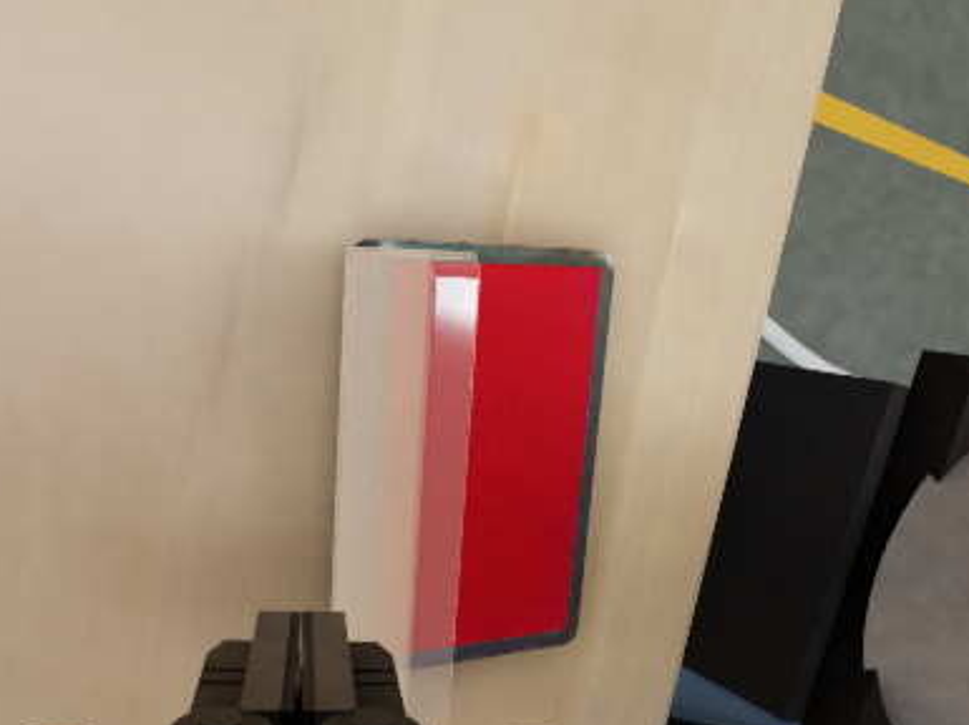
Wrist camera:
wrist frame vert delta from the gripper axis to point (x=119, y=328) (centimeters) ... up 4.6
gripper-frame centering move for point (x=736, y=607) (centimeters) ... right 18.3, then down 8.7
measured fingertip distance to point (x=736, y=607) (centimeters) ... 32.3
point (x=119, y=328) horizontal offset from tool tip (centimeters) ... left 4.5
